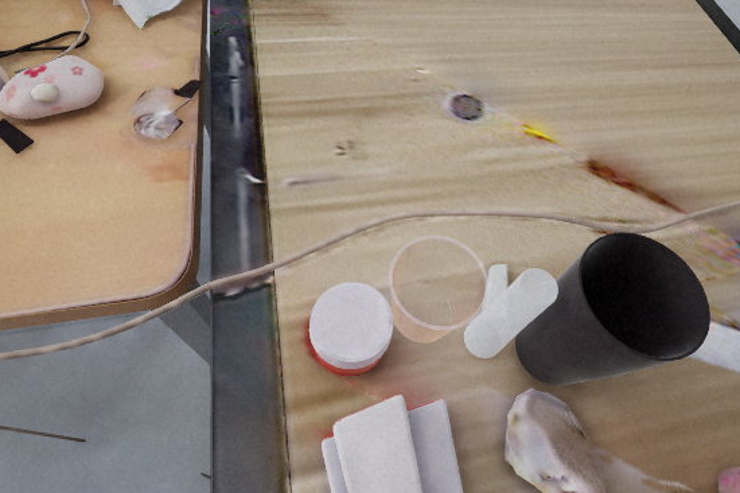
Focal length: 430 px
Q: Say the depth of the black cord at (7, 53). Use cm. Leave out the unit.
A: 48.5
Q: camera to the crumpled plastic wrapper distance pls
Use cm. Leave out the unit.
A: 48.4
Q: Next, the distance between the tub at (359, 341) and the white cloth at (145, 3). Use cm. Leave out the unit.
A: 52.8
